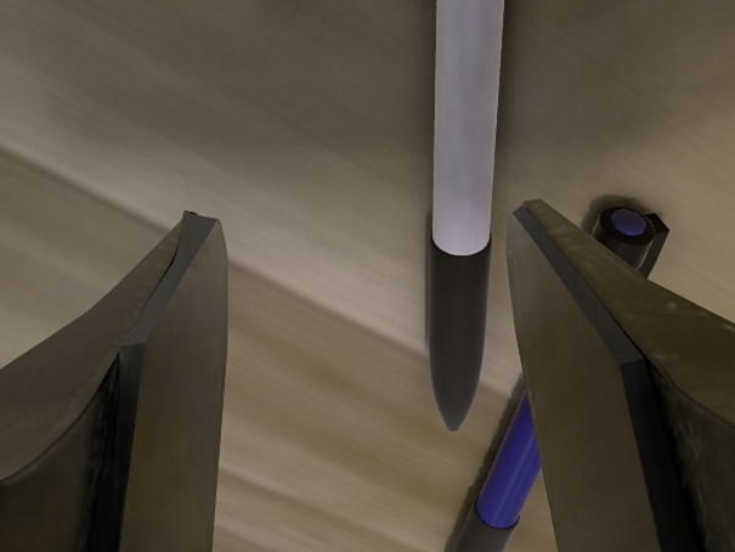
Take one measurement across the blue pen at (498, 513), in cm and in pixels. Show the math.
Real size ≈ 1.1 cm
Edges: (473, 502), (518, 523)
Size in the image = √((518 − 473)² + (523 − 502)²) = 50 px
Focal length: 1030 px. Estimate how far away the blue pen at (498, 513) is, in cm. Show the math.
Distance = focal length × real size / size in the image = 1030 × 1.1 / 50 = 22.7 cm
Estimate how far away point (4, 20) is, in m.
0.160
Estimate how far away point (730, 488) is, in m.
0.072
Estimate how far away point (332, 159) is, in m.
0.176
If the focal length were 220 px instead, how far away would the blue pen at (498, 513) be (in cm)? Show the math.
Distance = focal length × real size / size in the image = 220 × 1.1 / 50 = 4.8 cm
